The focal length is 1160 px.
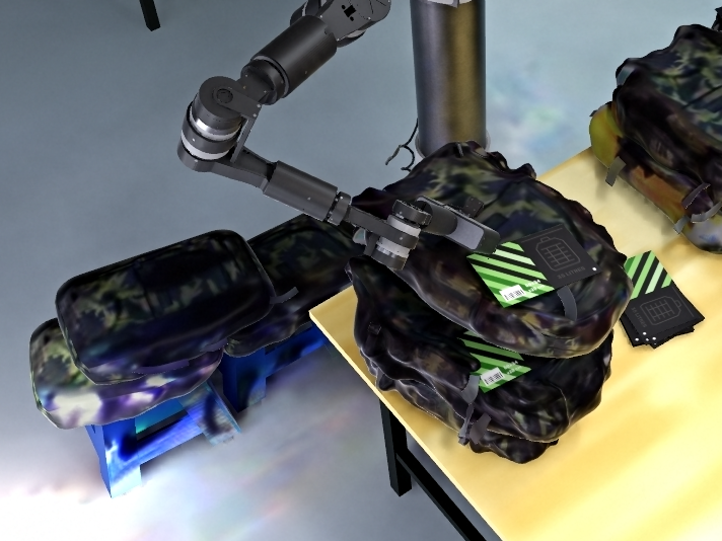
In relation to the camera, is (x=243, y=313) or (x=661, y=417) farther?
(x=243, y=313)

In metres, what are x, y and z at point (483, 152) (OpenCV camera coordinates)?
(0.243, -0.235, 2.306)

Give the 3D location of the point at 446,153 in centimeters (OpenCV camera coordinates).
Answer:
(16.8, -22.9, 227.1)

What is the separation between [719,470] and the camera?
219.7cm

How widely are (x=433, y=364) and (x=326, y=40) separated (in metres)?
0.648

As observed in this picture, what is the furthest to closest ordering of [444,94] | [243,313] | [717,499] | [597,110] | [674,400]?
1. [243,313]
2. [597,110]
3. [444,94]
4. [674,400]
5. [717,499]

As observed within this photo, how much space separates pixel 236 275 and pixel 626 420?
43.84 inches

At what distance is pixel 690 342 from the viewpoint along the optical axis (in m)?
2.391

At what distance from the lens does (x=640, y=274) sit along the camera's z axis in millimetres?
2489

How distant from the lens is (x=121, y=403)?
9.500ft

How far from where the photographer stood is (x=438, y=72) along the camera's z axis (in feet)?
8.134

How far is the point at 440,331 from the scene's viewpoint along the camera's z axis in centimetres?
218.9

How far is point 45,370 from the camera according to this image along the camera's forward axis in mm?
2952

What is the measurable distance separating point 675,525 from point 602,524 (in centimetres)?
13.3

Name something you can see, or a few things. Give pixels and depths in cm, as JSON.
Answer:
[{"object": "piled card", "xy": [659, 299], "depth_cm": 244.4}, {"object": "camo backpack", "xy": [682, 194], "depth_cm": 249.8}, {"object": "black green striped card", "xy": [506, 276], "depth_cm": 201.3}]

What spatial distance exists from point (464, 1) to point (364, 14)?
41.2 centimetres

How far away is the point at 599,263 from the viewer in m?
2.048

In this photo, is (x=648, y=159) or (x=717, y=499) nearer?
(x=717, y=499)
